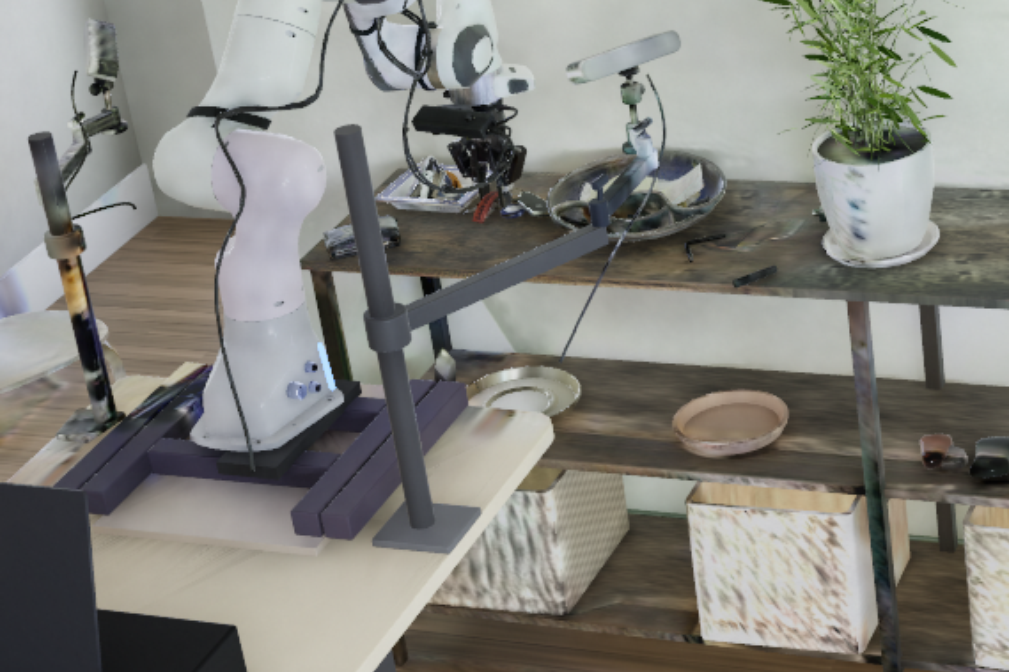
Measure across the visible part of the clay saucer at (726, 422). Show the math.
Physical size ≈ 18.0 cm
Edge pixels: (672, 422), (786, 422)
Apparent size = 786 - 672 = 114 px
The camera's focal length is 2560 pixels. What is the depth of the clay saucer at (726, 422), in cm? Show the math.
Depth = focal length × physical size / apparent size = 2560 × 18.0 / 114 = 404.2 cm
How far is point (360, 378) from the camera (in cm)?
449.0
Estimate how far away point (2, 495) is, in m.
2.81
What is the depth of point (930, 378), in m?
3.99
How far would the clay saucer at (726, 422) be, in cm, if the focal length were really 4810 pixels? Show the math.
Depth = focal length × physical size / apparent size = 4810 × 18.0 / 114 = 759.5 cm
